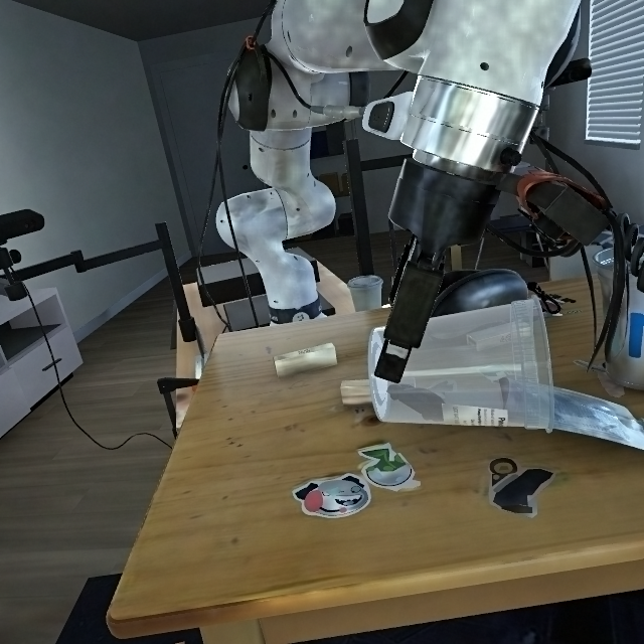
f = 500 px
Query: Is the camera more than 20 inches away from the transparent container seen at 443,382? (yes/no)
Result: no
Query: From where this photo was taken, how far away is the tub seen at 366,294?
Result: From the lens, the tub seen at 366,294 is about 49.6 inches away.
Query: how far is the wooden block seen at 299,360 from the tub seen at 366,294 in real life
Result: In the real scene, the tub seen at 366,294 and the wooden block seen at 299,360 are separated by 26.6 inches, point to point.
Query: Depth check: which is nearer the camera, point 340,582 or the wooden block seen at 299,360?
Result: The nearer to the camera, of point 340,582 and the wooden block seen at 299,360, is point 340,582.
Query: I want to know how far point 315,214 is from the camera.
Result: The distance between the lens and point 315,214 is 40.6 inches.
Query: Please tell me the depth of point 235,506 as seen from the camera.
Result: Point 235,506 is at a depth of 16.1 inches.
